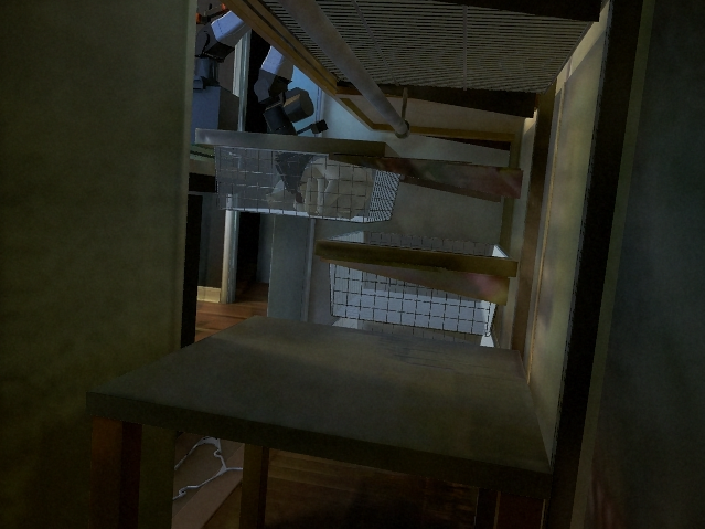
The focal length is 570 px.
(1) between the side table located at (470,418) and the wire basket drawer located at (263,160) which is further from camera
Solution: The wire basket drawer.
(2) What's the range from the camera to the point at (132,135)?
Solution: 86 centimetres.
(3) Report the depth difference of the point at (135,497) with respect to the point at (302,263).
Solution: -112 centimetres.
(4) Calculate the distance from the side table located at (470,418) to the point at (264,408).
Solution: 27 centimetres.
